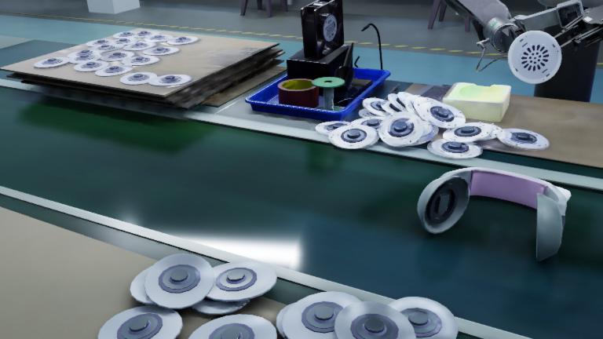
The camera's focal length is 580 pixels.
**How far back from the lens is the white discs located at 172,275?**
about 69.1 centimeters

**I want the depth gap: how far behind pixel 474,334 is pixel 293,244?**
about 18.3 centimeters

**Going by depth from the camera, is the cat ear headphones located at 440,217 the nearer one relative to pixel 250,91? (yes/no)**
yes

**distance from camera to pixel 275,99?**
about 135.3 centimeters

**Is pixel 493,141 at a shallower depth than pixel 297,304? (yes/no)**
no

